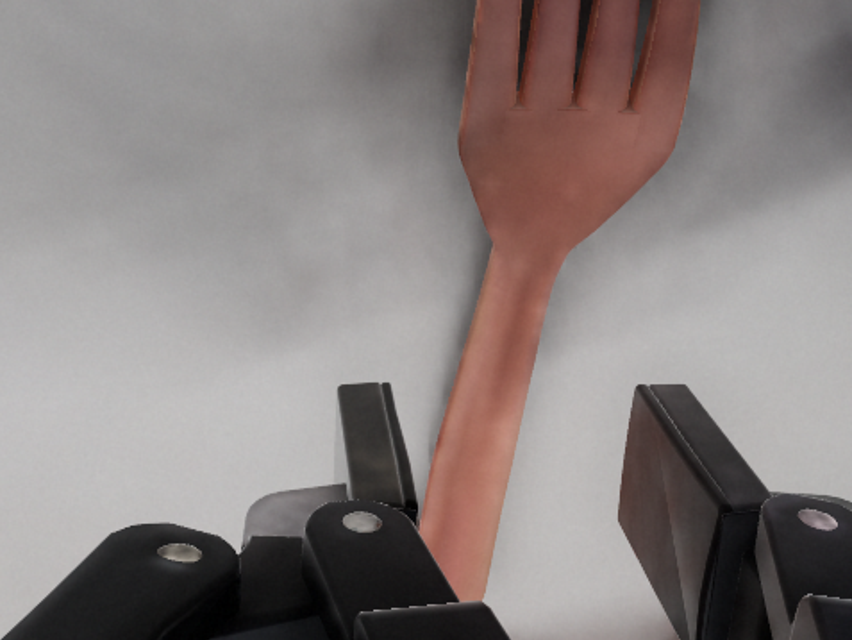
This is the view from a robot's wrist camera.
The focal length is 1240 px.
Pointing the fingers straight at the spot at (2, 601) calls for a shift of 3.5 inches to the left and 2.4 inches down.
Along the tool axis, the spot at (2, 601) sits beyond the tool tip by 2.2 inches.
